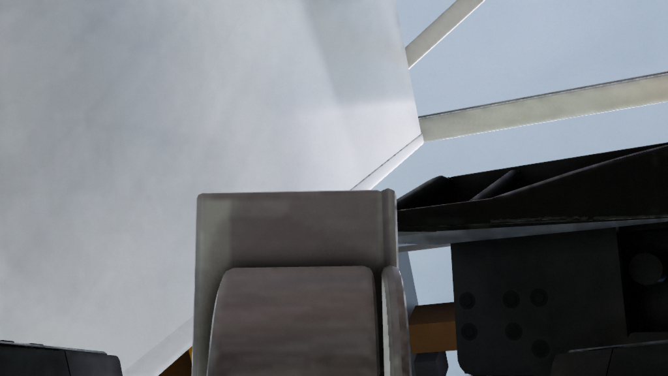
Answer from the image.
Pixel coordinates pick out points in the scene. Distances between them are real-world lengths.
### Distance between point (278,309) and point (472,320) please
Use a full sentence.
From point (278,309) to point (472,320) it is 0.137 m.

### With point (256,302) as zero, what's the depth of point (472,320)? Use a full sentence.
Seen from the camera, point (472,320) lies further off than point (256,302) by about 0.124 m.

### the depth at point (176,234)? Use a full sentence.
The camera sees point (176,234) at a depth of 0.313 m.

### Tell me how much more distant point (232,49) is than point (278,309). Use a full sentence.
Along the viewing axis, point (232,49) lies beyond point (278,309) by 0.301 m.

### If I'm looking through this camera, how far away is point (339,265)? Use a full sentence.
The depth of point (339,265) is 0.107 m.

